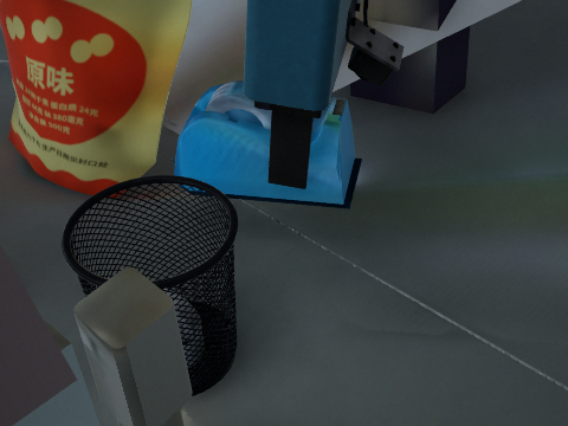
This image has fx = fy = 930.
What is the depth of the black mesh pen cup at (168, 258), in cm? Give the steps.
Physical size ≈ 10.4 cm
Opposite edges: (98, 192), (236, 321)
Size in pixels = √((236 − 98)² + (321 − 192)²) = 189 px
Depth = focal length × physical size ÷ size in pixels = 930 × 10.4 ÷ 189 = 51.2 cm
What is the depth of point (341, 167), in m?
0.575
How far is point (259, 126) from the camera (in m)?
0.606
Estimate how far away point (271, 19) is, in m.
0.463
